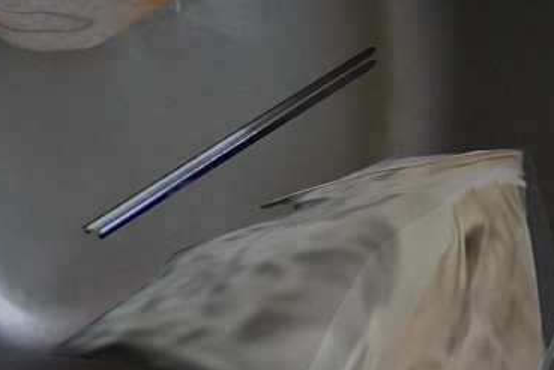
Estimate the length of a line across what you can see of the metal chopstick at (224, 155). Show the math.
Real size: about 20.5 cm
Edges: (99, 235), (376, 60)
Size in pixels = sqrt((376 - 99)^2 + (235 - 60)^2) = 328 px
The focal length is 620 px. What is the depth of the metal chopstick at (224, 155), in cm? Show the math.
Distance = focal length * real size / size in pixels = 620 * 20.5 / 328 = 38.8 cm
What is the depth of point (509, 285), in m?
0.172
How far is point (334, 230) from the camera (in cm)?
12.9
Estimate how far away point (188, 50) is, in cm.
37.9
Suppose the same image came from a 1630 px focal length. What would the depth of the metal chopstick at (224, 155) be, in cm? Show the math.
Distance = focal length * real size / size in pixels = 1630 * 20.5 / 328 = 101.9 cm
